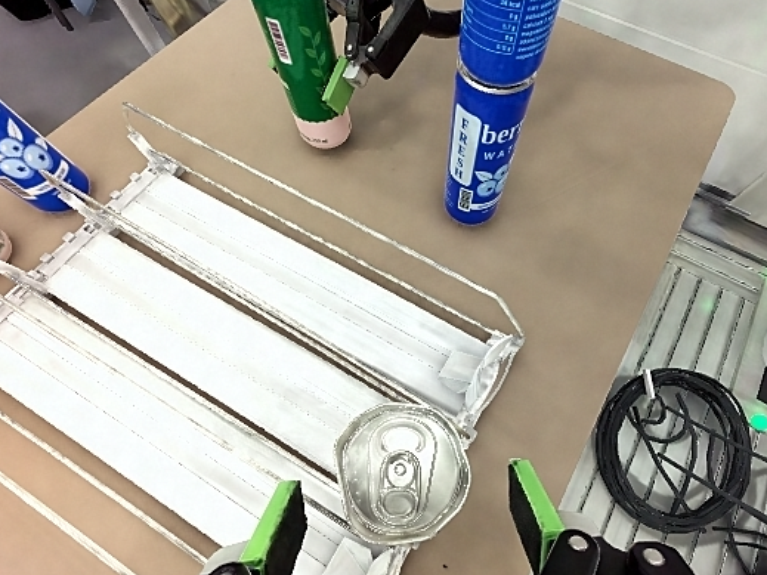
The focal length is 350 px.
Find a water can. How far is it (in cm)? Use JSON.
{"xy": [498, 118], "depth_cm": 22.9}
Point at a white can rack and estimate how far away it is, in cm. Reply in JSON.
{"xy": [309, 410], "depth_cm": 26.6}
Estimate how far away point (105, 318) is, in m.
0.285
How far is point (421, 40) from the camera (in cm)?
42.3
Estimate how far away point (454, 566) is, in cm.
24.3
